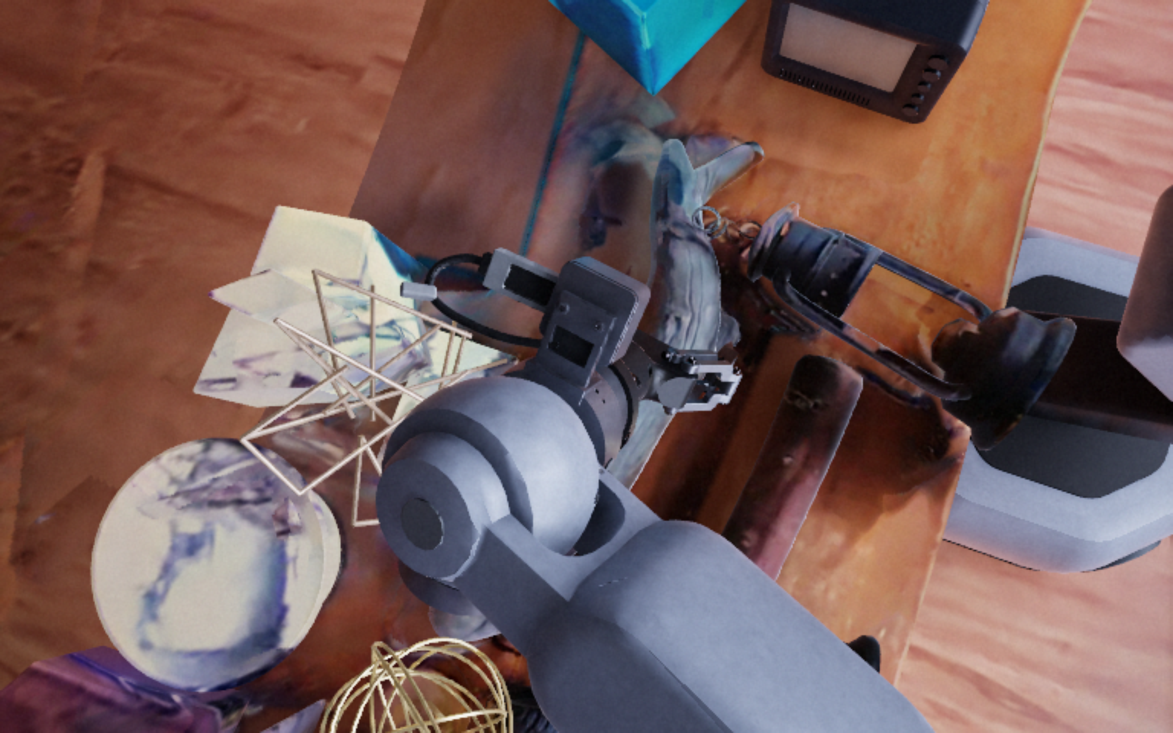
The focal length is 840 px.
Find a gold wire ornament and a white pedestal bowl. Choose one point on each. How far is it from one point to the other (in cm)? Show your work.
Gold wire ornament: at (440, 694), depth ≈ 83.6 cm
White pedestal bowl: at (202, 519), depth ≈ 82.0 cm
Offset across the image ≈ 29.1 cm
Depth offset = 83.6 − 82.0 = 1.6 cm
Total distance = √(offset across the image² + depth offset²) = √(29.1² + 1.6²) = 29.1 cm
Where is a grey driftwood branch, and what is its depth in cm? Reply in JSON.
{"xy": [685, 289], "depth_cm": 79.4}
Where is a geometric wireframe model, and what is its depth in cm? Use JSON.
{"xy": [455, 367], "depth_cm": 81.9}
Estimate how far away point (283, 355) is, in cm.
80.5
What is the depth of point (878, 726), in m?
0.32
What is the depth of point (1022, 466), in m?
1.25
